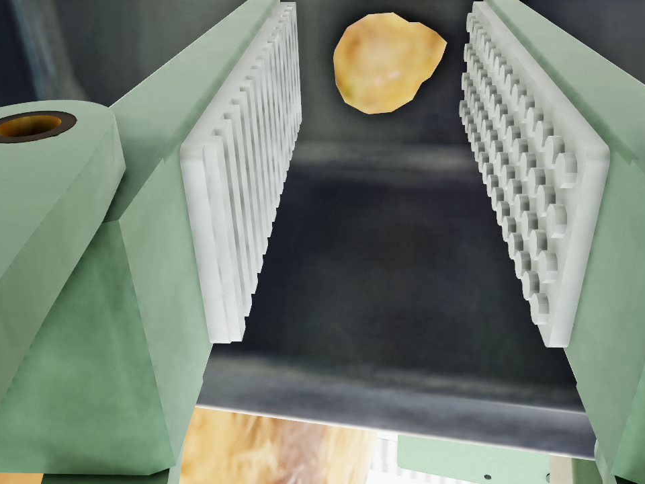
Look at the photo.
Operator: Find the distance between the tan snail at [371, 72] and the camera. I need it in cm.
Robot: 11.5 centimeters.
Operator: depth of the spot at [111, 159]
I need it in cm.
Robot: 4.2 centimeters.
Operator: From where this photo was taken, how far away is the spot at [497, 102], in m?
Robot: 0.083 meters.
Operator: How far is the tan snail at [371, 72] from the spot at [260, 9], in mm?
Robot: 25 millimeters.
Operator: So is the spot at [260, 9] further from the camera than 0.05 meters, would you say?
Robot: Yes.
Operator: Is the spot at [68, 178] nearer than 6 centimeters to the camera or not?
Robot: Yes.
